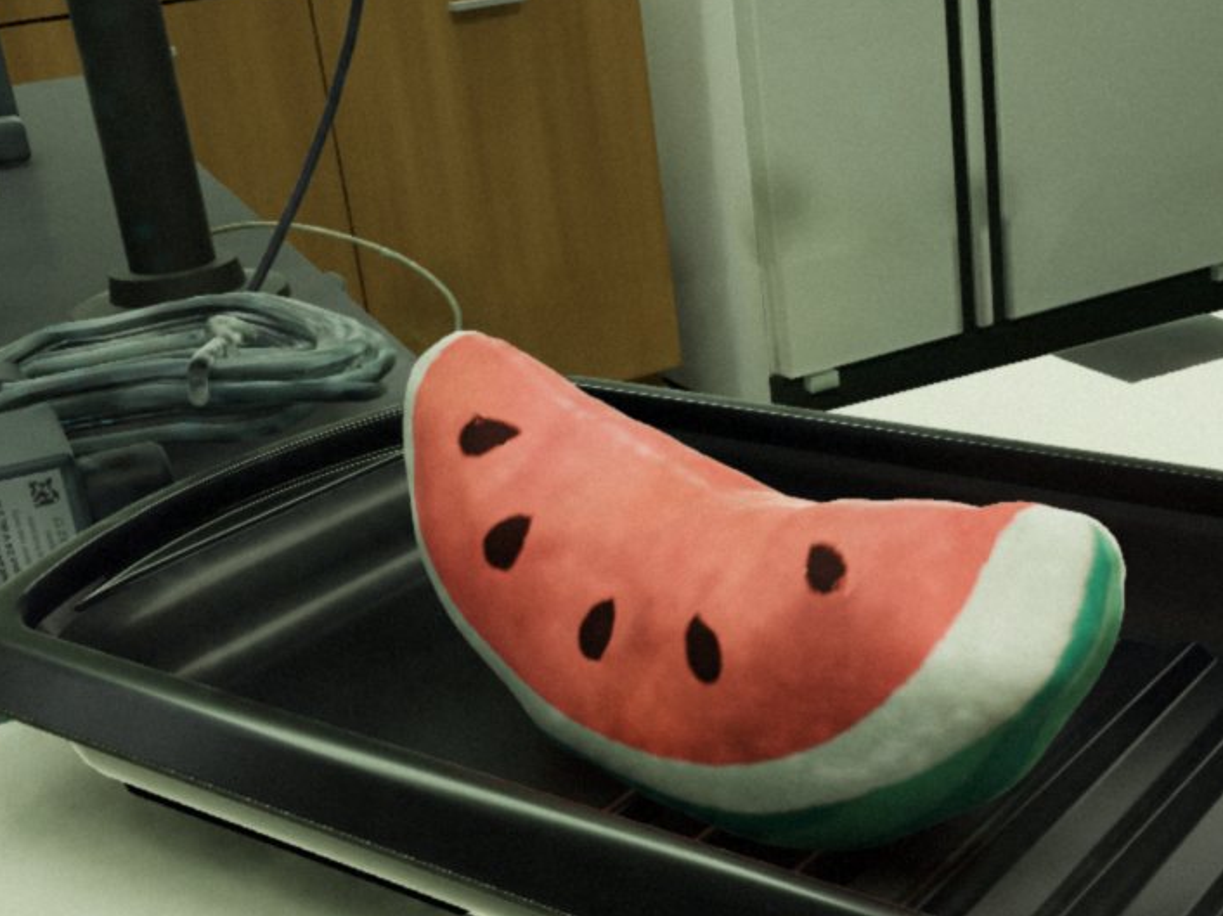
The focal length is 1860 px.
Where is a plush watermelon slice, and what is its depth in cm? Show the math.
Pixel: (693, 662)
Endpoints: (672, 808), (769, 488)
Size in pixels = sqrt((769 - 672)^2 + (808 - 488)^2) = 334 px
True size: about 4.7 cm
Depth = focal length * true size / size in pixels = 1860 * 4.7 / 334 = 26.2 cm
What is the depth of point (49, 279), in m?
0.850
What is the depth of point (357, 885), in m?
0.273
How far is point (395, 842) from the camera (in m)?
0.228
